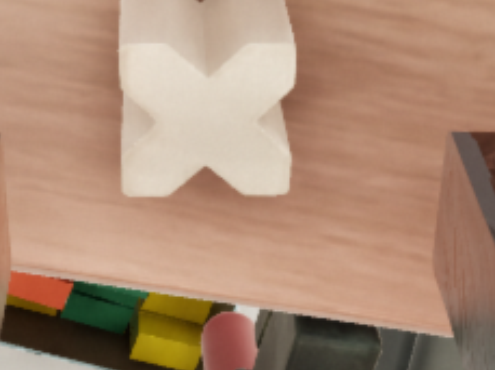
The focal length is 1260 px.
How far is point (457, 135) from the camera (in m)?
0.151
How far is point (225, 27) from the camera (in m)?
0.176
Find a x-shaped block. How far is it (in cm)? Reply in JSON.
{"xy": [197, 87], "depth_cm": 16.9}
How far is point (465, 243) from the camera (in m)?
0.143
